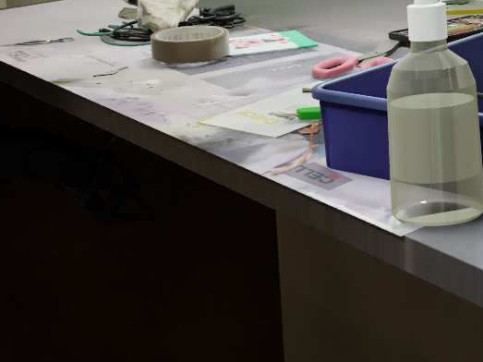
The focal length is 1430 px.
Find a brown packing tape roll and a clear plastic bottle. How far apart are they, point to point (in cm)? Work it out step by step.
Brown packing tape roll: at (166, 51), depth ≈ 167.2 cm
Clear plastic bottle: at (443, 192), depth ≈ 106.5 cm
Gap across the image ≈ 28.0 cm
Depth gap = 167.2 − 106.5 = 60.7 cm
Straight-line distance = √(gap across the image² + depth gap²) = √(28.0² + 60.7²) = 66.8 cm
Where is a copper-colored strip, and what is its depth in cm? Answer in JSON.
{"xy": [304, 132], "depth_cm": 135.3}
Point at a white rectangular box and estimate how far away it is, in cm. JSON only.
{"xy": [468, 7], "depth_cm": 157.0}
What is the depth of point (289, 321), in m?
2.56
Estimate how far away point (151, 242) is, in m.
2.34
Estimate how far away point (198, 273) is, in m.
2.40
